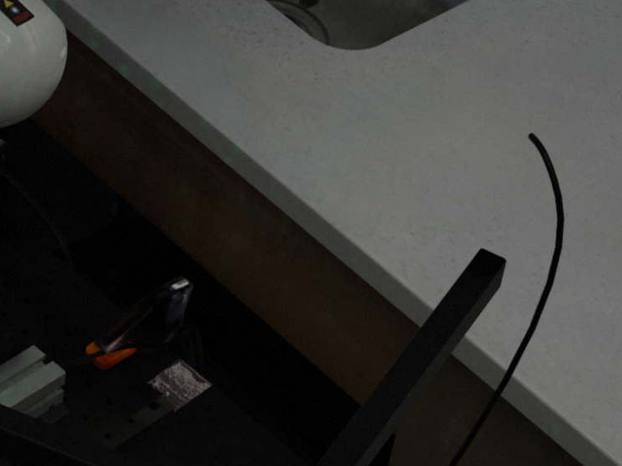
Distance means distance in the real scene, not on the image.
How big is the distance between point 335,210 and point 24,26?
1.401ft

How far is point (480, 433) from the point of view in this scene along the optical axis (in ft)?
7.58

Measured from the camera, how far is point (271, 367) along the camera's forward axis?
3.30 metres

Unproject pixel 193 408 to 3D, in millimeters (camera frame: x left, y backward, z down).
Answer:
(97, -2338, 146)

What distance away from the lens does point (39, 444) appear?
1.76 meters

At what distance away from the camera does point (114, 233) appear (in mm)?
2968

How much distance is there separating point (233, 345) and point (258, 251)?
2.961 feet

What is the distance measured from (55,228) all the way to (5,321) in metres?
0.12

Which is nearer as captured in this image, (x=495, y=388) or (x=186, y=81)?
(x=495, y=388)

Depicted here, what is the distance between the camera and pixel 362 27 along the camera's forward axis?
9.008ft

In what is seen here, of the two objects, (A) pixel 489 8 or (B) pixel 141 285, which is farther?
(B) pixel 141 285

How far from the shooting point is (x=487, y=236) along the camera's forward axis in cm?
232.8

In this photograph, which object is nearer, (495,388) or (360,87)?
(495,388)

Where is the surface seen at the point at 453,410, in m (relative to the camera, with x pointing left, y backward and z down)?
(-0.117, -2.326, 0.146)

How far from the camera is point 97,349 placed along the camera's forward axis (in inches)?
92.11

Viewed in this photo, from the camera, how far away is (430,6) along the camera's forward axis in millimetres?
2768

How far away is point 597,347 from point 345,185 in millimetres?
259

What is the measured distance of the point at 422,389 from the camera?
1823 millimetres

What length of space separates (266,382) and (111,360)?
100.0 centimetres

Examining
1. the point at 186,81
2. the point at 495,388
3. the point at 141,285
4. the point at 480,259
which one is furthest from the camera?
the point at 141,285

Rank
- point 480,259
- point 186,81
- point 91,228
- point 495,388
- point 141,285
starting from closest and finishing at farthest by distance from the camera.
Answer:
point 480,259, point 495,388, point 186,81, point 91,228, point 141,285

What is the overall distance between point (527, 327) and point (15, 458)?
0.60 meters

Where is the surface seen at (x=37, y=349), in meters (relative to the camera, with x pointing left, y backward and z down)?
(0.223, -2.294, 0.095)
